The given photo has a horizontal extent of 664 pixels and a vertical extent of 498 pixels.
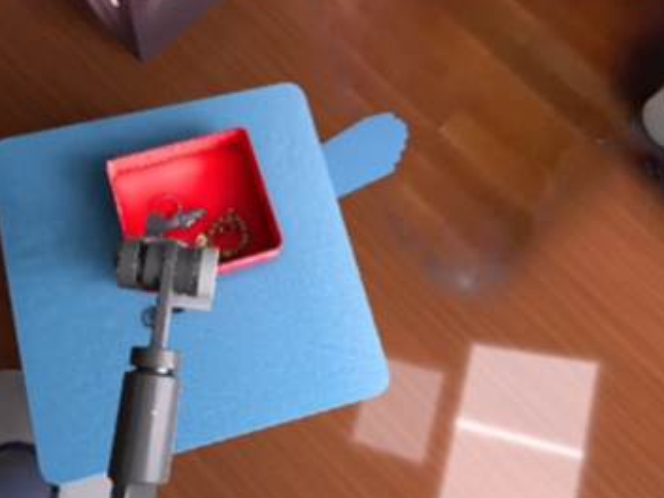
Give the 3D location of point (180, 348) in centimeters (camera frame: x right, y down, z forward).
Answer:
(-26.1, 16.7, 99.7)

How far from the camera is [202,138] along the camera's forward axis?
3.358 feet

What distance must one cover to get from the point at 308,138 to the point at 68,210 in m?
0.46

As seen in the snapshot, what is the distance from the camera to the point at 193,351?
1.00 m

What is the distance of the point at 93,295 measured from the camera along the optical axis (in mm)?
988

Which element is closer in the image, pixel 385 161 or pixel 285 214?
pixel 285 214

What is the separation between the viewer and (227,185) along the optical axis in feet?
3.53

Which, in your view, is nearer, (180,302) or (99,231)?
(180,302)

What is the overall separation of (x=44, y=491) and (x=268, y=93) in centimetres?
98.9

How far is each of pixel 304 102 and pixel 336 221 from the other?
242 mm

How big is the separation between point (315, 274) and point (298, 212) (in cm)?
11.8

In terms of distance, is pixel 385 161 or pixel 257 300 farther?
pixel 385 161

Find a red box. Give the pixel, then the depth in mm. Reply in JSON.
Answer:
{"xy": [227, 163], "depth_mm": 1087}

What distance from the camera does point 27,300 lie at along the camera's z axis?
0.96m

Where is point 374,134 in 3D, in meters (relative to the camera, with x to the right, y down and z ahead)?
(0.112, -0.329, 1.737)

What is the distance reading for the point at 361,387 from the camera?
104.3 centimetres

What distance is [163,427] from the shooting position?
0.57 meters

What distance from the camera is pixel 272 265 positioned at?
106.1 centimetres
